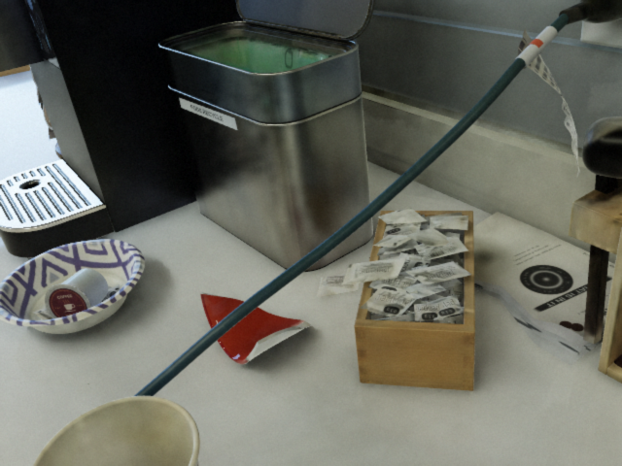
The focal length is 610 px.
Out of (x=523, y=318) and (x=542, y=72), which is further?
(x=523, y=318)

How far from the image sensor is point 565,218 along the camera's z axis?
2.009ft

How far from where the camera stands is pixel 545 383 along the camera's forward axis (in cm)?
47.2

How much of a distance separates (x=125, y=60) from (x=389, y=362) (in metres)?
0.458

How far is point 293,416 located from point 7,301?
1.064ft

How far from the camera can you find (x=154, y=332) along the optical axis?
0.585 meters

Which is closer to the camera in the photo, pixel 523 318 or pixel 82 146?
pixel 523 318

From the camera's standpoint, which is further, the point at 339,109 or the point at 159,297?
the point at 159,297

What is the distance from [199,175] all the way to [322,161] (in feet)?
0.662

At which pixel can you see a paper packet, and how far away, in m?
[453,247], 0.520 m

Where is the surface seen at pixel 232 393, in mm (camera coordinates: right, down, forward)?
(-65, 133, 503)

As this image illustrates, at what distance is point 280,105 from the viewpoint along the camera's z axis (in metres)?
0.545

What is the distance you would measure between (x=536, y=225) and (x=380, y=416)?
0.987 ft

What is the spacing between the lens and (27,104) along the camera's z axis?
1.304 m

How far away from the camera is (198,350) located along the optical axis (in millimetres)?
404

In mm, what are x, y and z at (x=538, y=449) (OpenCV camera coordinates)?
(159, 151, 423)

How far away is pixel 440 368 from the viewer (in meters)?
0.468

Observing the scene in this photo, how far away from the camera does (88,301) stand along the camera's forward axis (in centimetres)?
58.3
